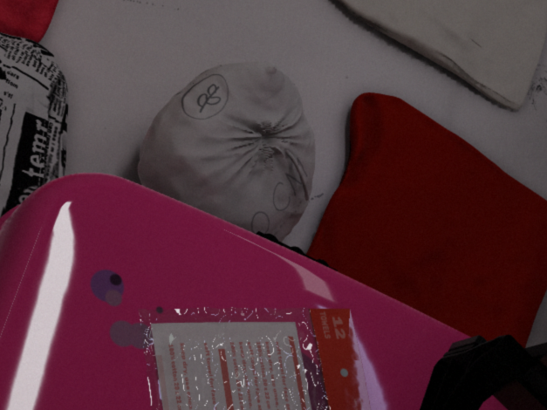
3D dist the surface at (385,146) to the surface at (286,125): 0.6 feet
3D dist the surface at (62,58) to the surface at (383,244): 1.0 feet
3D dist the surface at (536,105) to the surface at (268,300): 1.9 feet
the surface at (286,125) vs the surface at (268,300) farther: the surface at (286,125)
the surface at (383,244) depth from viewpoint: 4.3 feet
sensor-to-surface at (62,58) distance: 4.2 feet
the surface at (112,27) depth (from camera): 4.3 feet
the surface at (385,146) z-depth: 4.5 feet
